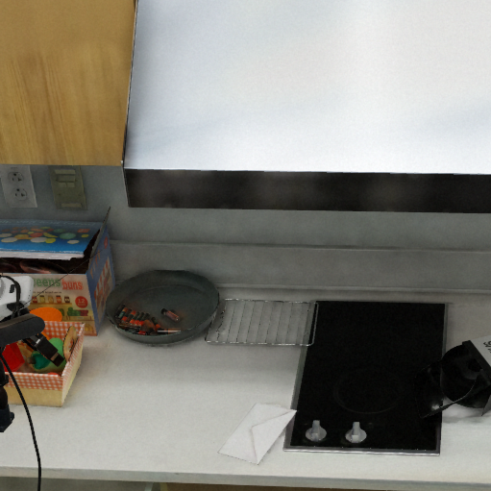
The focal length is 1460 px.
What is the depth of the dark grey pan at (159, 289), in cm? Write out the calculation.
True size ≈ 23.9 cm
Edges: (104, 307), (216, 307)
Size in pixels = 216 − 104 = 112 px
Distance = focal length × true size / size in pixels = 1460 × 23.9 / 112 = 311.6 cm
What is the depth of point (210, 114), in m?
2.418
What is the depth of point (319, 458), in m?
2.779
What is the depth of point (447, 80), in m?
2.403
